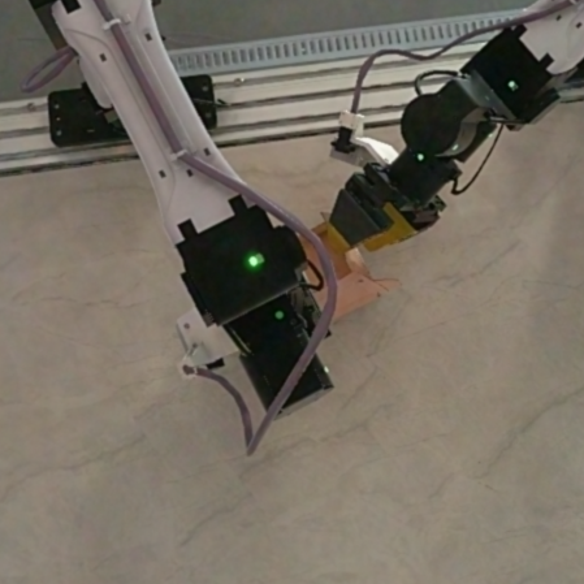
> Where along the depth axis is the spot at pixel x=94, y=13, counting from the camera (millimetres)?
553 millimetres.
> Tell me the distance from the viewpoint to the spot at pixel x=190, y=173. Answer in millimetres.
559 millimetres.
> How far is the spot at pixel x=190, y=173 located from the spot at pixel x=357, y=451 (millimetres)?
486 millimetres.
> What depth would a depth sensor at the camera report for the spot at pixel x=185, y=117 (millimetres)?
561 millimetres.
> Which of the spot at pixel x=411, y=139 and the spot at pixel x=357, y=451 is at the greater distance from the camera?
The spot at pixel x=357, y=451.
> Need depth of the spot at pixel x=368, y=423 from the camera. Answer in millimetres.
951 millimetres.
